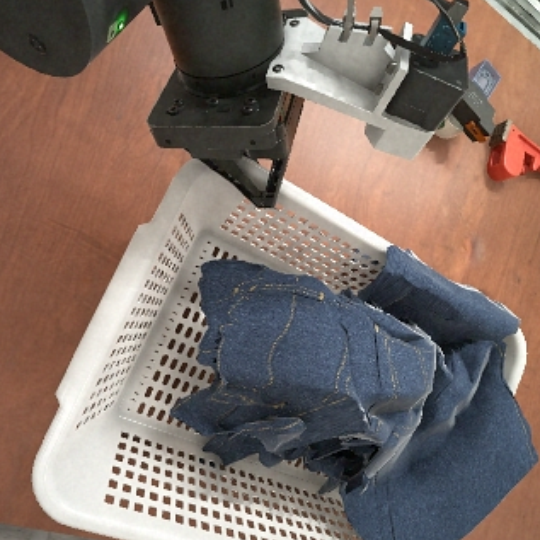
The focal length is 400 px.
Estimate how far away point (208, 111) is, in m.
0.192
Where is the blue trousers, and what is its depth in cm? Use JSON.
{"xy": [430, 351], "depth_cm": 28.7}
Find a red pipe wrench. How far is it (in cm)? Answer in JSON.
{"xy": [510, 162], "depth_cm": 47.4}
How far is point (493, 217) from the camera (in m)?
0.501
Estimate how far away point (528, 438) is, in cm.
34.1
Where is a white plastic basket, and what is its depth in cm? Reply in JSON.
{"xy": [75, 491], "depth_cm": 26.2}
